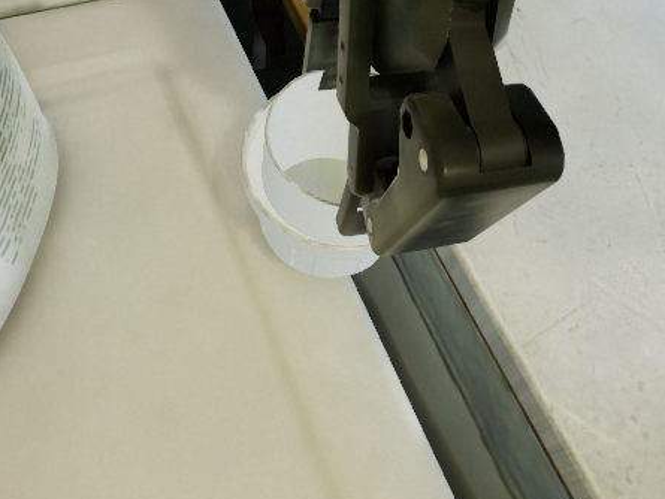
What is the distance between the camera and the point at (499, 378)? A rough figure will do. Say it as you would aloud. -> forty-three centimetres
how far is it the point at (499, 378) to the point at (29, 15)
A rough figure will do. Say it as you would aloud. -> thirty-five centimetres
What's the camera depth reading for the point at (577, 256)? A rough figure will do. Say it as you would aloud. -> forty-three centimetres
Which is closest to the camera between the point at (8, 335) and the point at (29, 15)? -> the point at (8, 335)
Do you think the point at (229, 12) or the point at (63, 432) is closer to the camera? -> the point at (63, 432)
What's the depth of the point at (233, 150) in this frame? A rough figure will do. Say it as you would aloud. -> thirty-four centimetres
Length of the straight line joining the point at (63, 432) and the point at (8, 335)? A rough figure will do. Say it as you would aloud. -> five centimetres
